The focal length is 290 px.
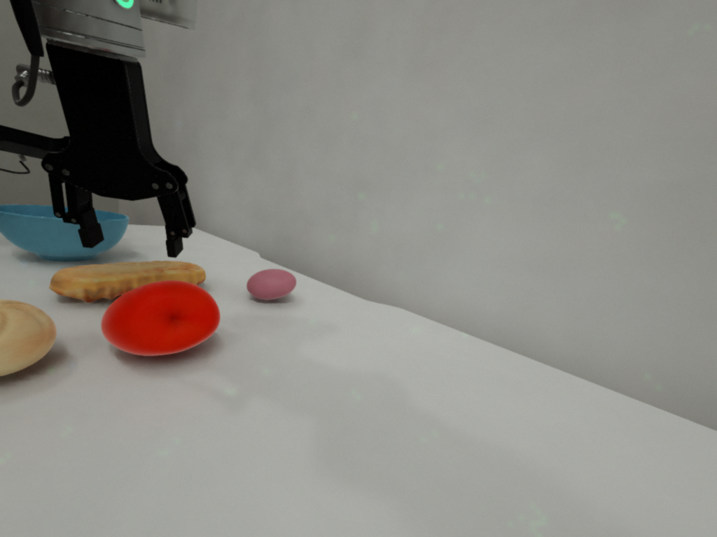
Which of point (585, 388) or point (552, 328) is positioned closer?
point (585, 388)

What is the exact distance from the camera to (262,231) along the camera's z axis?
728 mm

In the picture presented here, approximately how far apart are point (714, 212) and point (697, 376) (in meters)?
0.16

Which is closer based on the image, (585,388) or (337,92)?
(585,388)

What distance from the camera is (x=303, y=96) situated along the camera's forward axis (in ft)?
1.98

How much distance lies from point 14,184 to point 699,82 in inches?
81.71

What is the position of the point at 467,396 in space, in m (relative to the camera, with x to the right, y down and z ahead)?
(0.097, 0.115, 0.258)

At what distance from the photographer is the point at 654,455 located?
8.72 inches

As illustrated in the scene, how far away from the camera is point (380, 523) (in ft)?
0.47

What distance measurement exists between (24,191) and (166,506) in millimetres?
1863

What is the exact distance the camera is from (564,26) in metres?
0.33

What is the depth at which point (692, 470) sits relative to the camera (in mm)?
212

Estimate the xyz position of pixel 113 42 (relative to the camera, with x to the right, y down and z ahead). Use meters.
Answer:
(-0.150, -0.139, 0.177)

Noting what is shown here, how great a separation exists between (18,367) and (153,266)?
0.20m

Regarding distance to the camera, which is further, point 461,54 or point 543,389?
point 461,54

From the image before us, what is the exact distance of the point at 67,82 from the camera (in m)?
0.19

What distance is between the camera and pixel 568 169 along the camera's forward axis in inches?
13.24
